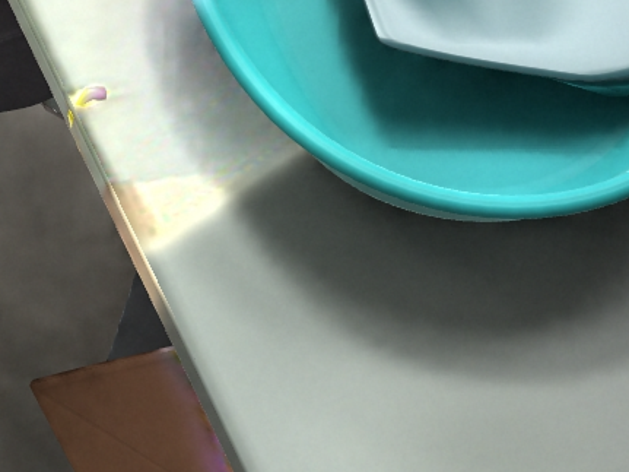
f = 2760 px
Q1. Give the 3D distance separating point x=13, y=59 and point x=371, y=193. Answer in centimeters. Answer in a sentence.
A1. The direct distance between point x=13, y=59 and point x=371, y=193 works out to 40 cm.

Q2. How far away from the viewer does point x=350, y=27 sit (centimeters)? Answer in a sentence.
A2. Point x=350, y=27 lies at roughly 182 cm from the camera.

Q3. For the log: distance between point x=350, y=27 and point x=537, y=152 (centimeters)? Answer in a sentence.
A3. A string stretched from point x=350, y=27 to point x=537, y=152 would measure 15 cm.

